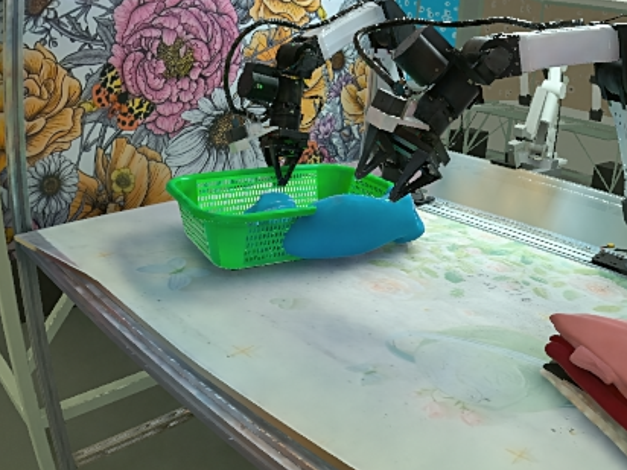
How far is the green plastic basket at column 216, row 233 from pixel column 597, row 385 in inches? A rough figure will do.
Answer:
22 inches.
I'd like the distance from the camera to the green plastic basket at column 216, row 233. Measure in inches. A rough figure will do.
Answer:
33 inches.
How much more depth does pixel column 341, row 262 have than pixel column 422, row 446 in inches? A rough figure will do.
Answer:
17 inches.
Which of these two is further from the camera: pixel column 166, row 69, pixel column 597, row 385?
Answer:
Pixel column 166, row 69.
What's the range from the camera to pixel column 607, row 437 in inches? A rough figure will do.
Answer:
20 inches.
